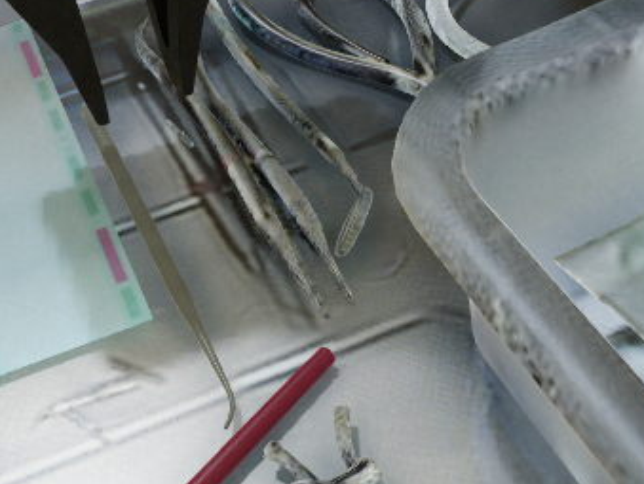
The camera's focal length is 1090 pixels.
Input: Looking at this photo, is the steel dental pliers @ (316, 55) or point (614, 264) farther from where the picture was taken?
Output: the steel dental pliers @ (316, 55)
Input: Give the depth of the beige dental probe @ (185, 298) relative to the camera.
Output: That's 297 millimeters.
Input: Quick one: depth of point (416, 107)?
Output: Roughly 245 millimeters.
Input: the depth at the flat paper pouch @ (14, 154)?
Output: I'd say 344 millimeters.
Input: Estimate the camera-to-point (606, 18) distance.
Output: The camera is 263 millimeters from point (606, 18).
